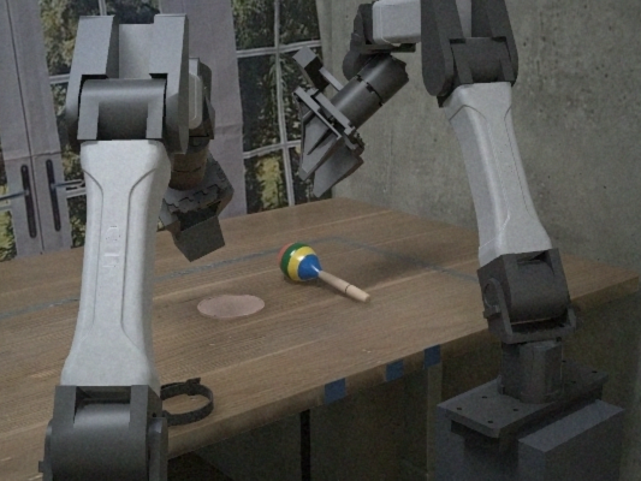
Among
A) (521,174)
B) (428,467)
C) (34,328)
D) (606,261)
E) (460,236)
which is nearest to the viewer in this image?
(521,174)

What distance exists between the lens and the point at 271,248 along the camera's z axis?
1588mm

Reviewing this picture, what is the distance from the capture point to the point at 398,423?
1.971 meters

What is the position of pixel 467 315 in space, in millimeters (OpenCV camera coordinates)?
(200, 102, 1255)

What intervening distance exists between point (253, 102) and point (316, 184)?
548 millimetres

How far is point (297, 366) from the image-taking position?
1094 millimetres

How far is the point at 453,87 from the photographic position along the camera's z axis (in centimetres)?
100.9

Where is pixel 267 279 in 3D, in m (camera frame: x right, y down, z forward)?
(-0.082, 0.061, 1.419)

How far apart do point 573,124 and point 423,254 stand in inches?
12.53

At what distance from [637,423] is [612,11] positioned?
0.653 meters

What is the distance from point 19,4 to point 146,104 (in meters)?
0.863

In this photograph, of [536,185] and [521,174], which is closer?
[521,174]

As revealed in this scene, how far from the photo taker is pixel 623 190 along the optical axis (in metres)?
1.435

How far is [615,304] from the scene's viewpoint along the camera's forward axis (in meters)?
1.485

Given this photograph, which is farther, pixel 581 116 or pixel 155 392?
pixel 581 116

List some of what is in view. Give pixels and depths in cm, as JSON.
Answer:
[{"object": "striped maraca", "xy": [303, 265], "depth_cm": 137.2}, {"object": "pink round coaster", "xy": [232, 303], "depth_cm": 130.1}]

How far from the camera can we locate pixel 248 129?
181.1cm

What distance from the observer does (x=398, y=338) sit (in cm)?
117.7
